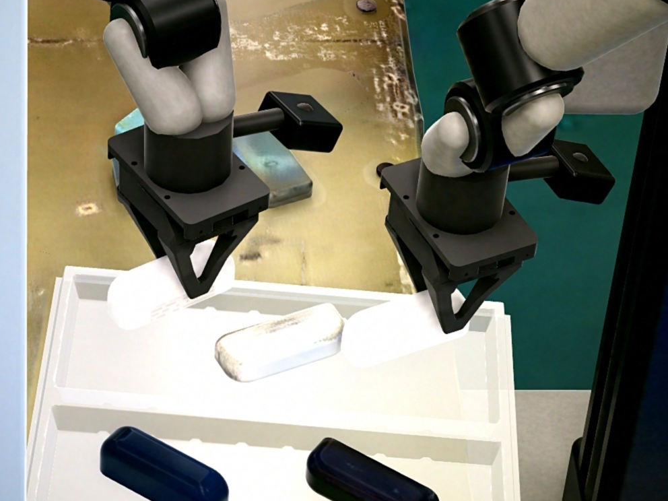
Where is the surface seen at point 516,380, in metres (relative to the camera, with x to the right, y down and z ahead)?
(0.191, 0.136, 2.941)

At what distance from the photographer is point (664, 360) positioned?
224.5 cm

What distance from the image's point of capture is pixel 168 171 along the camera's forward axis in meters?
1.785

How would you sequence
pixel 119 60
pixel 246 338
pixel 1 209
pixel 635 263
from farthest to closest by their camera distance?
pixel 635 263 > pixel 246 338 > pixel 119 60 > pixel 1 209

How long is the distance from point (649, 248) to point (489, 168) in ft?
1.561

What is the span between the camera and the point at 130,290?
184.2cm

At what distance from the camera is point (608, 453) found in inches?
91.68

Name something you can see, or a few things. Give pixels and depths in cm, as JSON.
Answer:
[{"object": "dark case", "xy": [357, 493], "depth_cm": 178.9}, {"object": "white rounded block", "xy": [246, 345], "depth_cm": 187.7}]

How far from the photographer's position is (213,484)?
177.9 cm

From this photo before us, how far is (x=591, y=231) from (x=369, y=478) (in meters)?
1.363

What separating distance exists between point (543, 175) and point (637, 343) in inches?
17.34

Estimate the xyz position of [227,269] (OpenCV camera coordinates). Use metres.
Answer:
(-0.071, 0.012, 1.876)

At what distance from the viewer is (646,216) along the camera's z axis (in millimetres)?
2198

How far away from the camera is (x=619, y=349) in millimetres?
2297

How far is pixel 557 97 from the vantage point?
1678 millimetres

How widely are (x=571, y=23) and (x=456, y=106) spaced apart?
5.31 inches

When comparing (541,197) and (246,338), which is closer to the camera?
(246,338)
